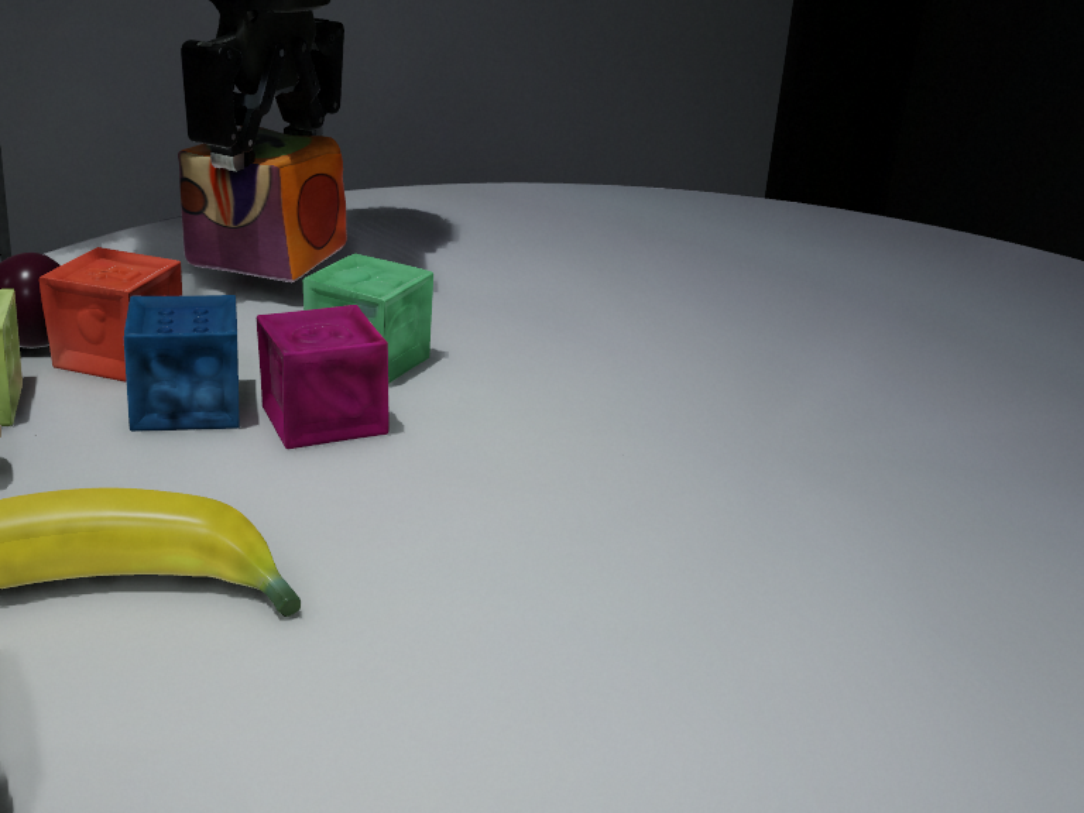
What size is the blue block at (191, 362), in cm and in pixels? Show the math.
True size ≈ 5.4 cm
Edges: (125, 364), (238, 361)
Size in pixels = √((238 − 125)² + (364 − 361)²) = 113 px
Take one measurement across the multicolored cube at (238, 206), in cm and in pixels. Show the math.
True size ≈ 10.5 cm
Edges: (180, 209), (345, 201)
Size in pixels = √((345 − 180)² + (209 − 201)²) = 165 px
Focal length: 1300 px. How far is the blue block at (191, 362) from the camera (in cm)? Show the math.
Depth = focal length × true size ÷ size in pixels = 1300 × 5.4 ÷ 113 = 62.1 cm
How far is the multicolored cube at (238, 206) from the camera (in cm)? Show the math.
Depth = focal length × true size ÷ size in pixels = 1300 × 10.5 ÷ 165 = 82.7 cm
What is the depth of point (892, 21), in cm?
172.6
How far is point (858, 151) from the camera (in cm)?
179.6
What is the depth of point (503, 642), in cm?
51.8
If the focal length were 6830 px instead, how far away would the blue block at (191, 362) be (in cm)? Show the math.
Depth = focal length × true size ÷ size in pixels = 6830 × 5.4 ÷ 113 = 326.4 cm
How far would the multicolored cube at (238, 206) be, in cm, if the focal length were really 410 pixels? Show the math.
Depth = focal length × true size ÷ size in pixels = 410 × 10.5 ÷ 165 = 26.1 cm
